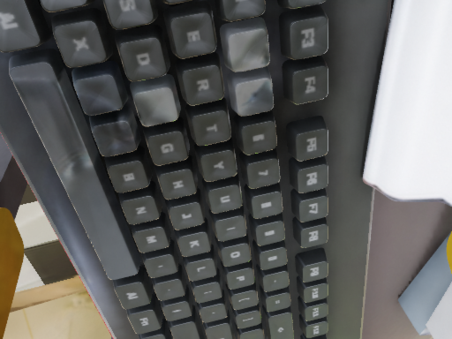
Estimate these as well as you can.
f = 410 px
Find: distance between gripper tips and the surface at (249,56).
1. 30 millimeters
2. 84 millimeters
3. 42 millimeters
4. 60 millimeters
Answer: 2
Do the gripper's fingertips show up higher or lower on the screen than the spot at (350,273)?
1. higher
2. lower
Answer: 1
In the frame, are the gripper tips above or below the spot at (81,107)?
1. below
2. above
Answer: 1
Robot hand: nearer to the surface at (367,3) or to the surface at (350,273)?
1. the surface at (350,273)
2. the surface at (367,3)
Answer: 2
